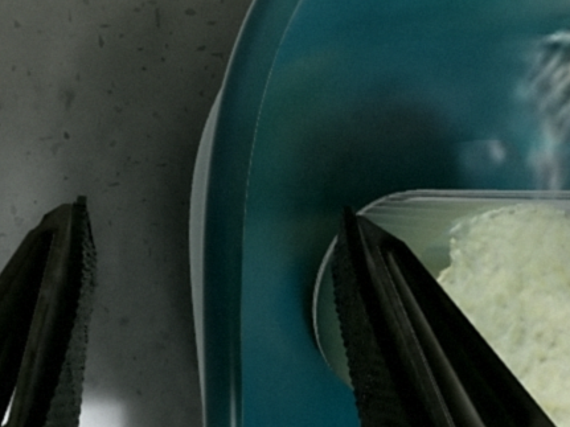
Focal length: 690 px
I need the actual distance from the point at [23, 7] to the point at [307, 262], not the on-screen one. (Unit: cm) Roughly is fine.
11 cm
I need the actual distance from the point at [37, 368] to the point at [109, 17], not the on-screen one. (Unit: cm) Roughly is fine.
12 cm
I need the actual distance from the point at [323, 341] to the point at [529, 58], not the on-screen one. (Unit: cm) Roughly is fine.
12 cm
Estimate depth: the point at [307, 262]. (Unit: cm) Roughly is fine.
22 cm
Give me the depth of the point at [109, 17]. (Unit: cm) Roughly is fine.
18 cm
